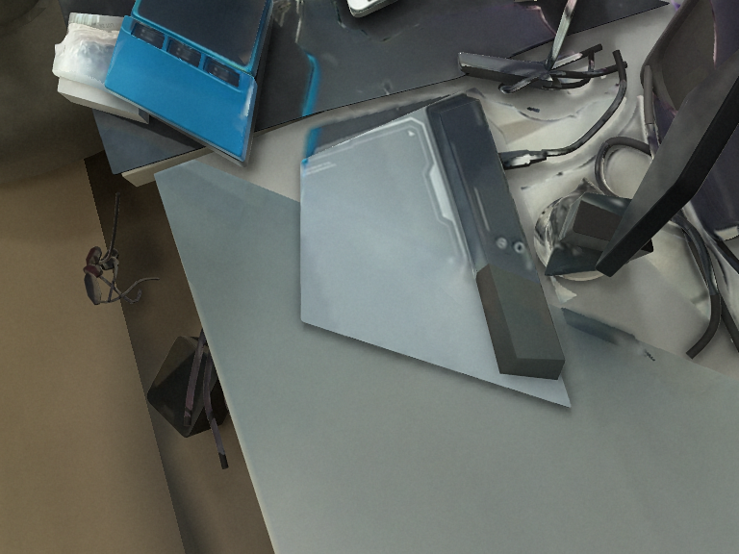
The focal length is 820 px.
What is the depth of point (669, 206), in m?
0.51
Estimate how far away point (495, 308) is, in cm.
66.3
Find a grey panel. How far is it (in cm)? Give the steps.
Position in the image: (465, 265)
Edges: (301, 317), (528, 245)
Size in the image = sqrt((528 - 301)^2 + (317 - 245)^2) = 238 px
Physical size ≈ 19.6 cm
Depth = focal length * physical size / size in the image = 820 * 19.6 / 238 = 67.5 cm
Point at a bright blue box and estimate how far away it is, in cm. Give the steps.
Position in the image: (175, 73)
Edges: (111, 58), (261, 84)
Size in the image = sqrt((261 - 111)^2 + (84 - 58)^2) = 152 px
Physical size ≈ 12.3 cm
Depth = focal length * physical size / size in the image = 820 * 12.3 / 152 = 66.4 cm
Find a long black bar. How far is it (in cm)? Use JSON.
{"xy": [682, 154], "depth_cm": 51.0}
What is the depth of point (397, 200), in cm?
69.0
